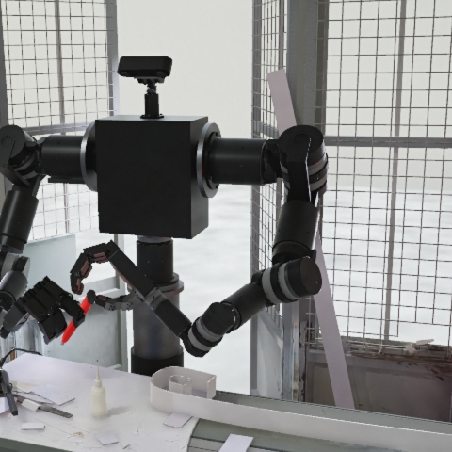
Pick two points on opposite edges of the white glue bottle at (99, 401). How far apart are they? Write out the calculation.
Real size: about 7.0 cm
Opposite edges: (99, 387), (99, 417)
Size in pixels = 417 - 387 = 30 px
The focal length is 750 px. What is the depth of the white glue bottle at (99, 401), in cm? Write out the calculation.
Depth = focal length * real size / size in pixels = 750 * 7.0 / 30 = 175.0 cm
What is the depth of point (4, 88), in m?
2.706
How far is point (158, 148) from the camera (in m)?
2.135
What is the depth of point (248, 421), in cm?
166.2
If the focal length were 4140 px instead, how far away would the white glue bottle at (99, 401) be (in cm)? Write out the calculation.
Depth = focal length * real size / size in pixels = 4140 * 7.0 / 30 = 966.0 cm
